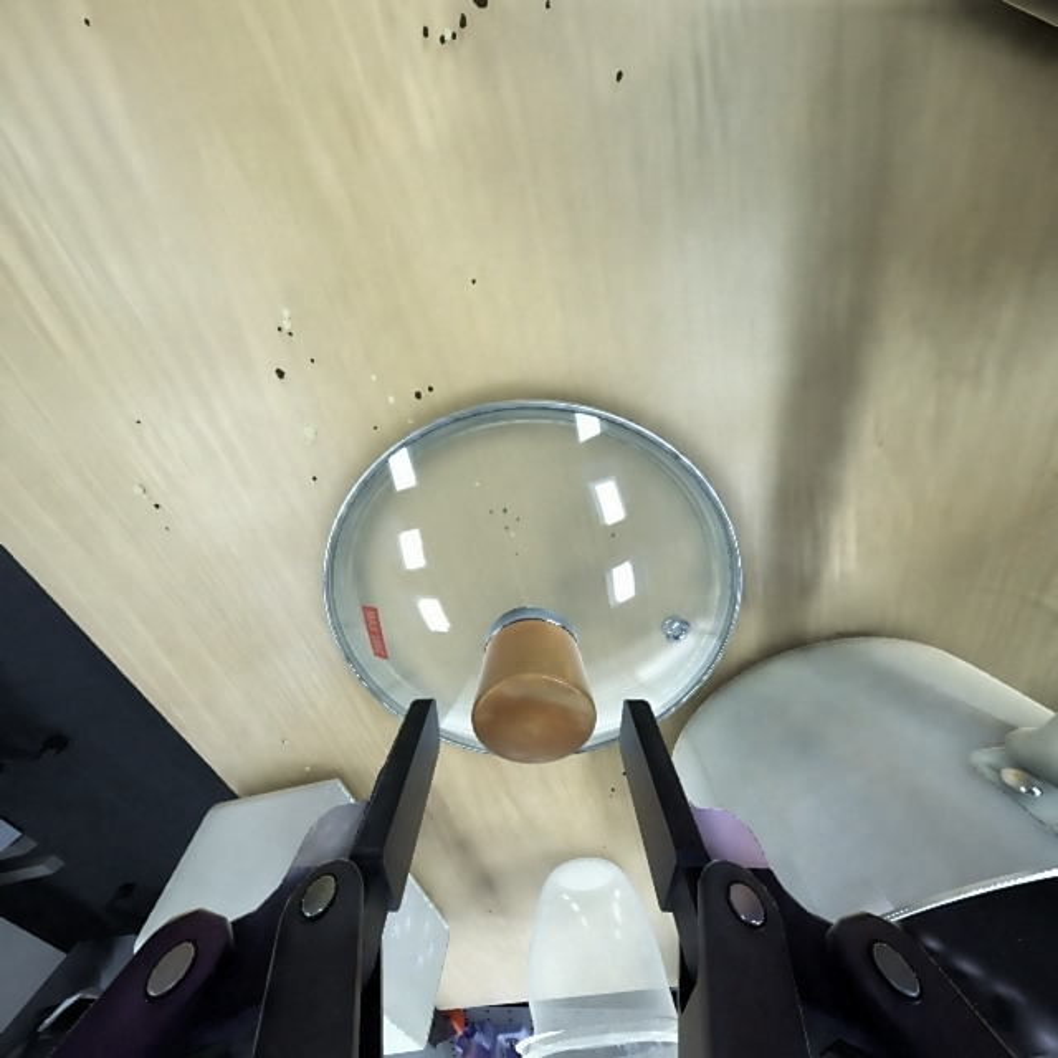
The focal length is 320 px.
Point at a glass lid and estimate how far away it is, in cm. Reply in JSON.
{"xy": [584, 610], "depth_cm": 11.3}
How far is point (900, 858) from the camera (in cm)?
8.8
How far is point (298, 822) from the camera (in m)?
0.164
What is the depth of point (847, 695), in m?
0.122
